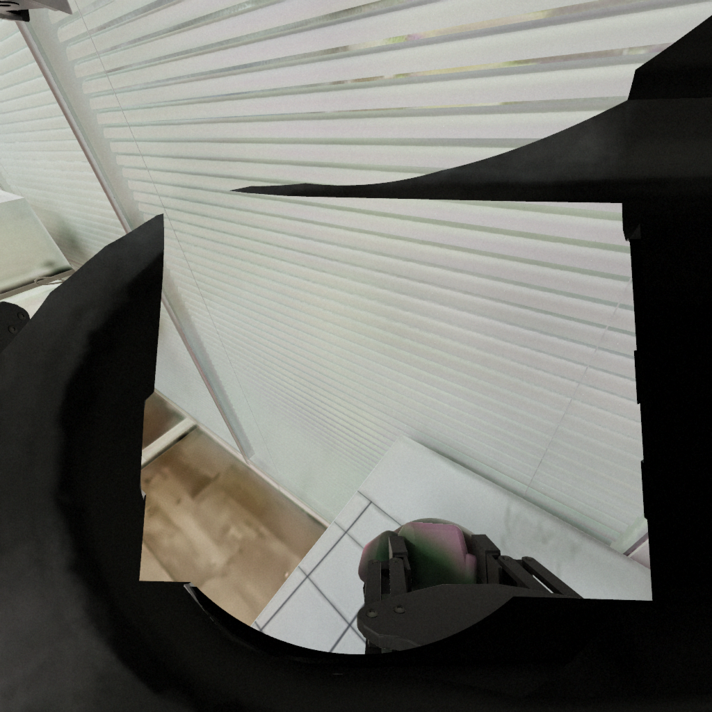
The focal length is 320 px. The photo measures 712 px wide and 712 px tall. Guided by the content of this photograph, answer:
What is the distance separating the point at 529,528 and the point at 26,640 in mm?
510

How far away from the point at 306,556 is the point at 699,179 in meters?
0.480

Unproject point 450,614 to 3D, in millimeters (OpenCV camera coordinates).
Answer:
(33, 91, 114)

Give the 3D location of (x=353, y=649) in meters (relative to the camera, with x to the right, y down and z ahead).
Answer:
(-0.003, 0.306, 0.338)

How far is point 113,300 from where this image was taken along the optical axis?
16mm

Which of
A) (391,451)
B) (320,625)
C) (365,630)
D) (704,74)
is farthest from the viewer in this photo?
(391,451)

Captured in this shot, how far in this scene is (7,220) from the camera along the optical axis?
3.450 feet

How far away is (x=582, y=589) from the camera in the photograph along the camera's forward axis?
1.185 feet

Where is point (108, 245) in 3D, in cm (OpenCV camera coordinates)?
(-1.1, -0.5, 1.4)

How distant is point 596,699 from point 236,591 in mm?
1323

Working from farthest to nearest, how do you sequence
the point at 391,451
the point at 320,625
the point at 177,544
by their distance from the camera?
1. the point at 177,544
2. the point at 391,451
3. the point at 320,625

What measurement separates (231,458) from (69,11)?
1502mm

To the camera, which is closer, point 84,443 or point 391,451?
point 84,443

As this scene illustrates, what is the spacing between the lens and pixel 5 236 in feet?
3.476

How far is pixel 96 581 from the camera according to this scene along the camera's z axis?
0.014 meters

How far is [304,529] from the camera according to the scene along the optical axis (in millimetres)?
1169

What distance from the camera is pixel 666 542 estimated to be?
12 mm

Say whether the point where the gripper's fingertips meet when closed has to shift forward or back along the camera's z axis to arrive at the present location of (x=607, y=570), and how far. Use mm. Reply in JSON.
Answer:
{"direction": "forward", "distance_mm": 192}

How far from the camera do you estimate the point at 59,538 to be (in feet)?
0.046

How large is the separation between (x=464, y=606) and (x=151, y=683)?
13.8cm

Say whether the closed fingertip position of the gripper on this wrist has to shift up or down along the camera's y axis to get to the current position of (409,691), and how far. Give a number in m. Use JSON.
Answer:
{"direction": "up", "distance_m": 0.096}

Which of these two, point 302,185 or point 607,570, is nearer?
point 302,185

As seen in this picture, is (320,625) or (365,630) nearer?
(365,630)

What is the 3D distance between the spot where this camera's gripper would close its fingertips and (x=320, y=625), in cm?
26.8

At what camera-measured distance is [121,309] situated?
0.62 inches

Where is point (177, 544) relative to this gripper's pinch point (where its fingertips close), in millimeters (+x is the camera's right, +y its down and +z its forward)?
(-689, 567, 986)
